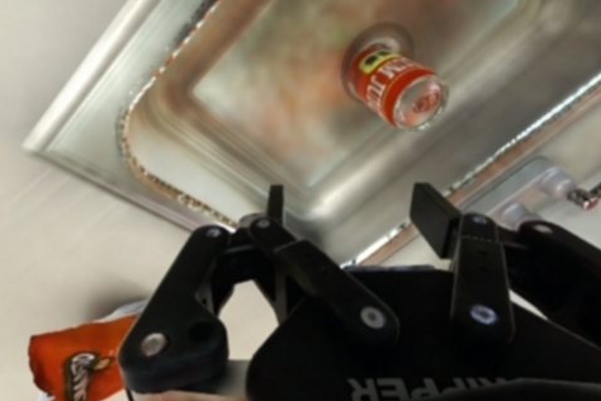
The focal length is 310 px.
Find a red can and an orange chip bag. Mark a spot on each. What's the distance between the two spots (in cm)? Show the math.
Red can: at (412, 108), depth ≈ 27.7 cm
Orange chip bag: at (85, 367), depth ≈ 28.1 cm
Gap across the image ≈ 37.7 cm
Depth gap = 28.1 − 27.7 = 0.4 cm
Distance = √(gap across the image² + depth gap²) = √(37.7² + 0.4²) = 37.7 cm
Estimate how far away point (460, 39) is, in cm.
36.3
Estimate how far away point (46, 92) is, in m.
0.192
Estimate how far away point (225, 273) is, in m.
0.114
